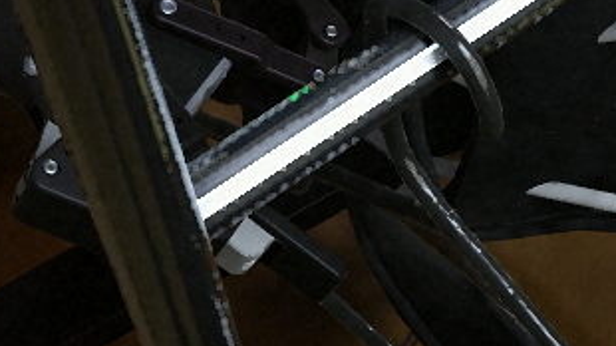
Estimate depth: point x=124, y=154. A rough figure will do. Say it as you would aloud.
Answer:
fifty-two centimetres
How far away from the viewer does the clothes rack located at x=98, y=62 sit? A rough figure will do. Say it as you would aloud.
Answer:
forty-nine centimetres
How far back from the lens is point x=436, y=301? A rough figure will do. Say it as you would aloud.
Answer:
eighty-nine centimetres
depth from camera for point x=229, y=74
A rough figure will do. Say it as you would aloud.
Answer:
seventy-three centimetres
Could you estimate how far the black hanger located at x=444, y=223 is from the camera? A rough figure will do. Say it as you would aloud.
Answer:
sixty-six centimetres
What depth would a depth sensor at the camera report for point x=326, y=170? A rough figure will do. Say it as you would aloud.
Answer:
seventy-two centimetres
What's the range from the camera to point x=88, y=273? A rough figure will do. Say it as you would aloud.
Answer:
one hundred fifty centimetres
